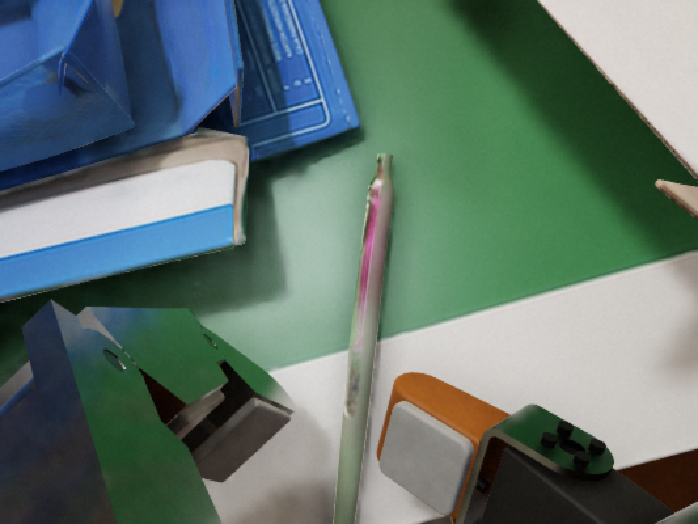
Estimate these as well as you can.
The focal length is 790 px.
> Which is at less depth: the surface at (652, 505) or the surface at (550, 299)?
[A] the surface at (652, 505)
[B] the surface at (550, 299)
A
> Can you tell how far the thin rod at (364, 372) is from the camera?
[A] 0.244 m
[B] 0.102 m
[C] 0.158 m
A
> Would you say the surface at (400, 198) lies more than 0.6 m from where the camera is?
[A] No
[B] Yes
A
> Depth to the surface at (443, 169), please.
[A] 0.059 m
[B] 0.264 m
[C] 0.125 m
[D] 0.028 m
B
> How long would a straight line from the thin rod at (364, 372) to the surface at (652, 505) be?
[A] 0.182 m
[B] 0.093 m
B
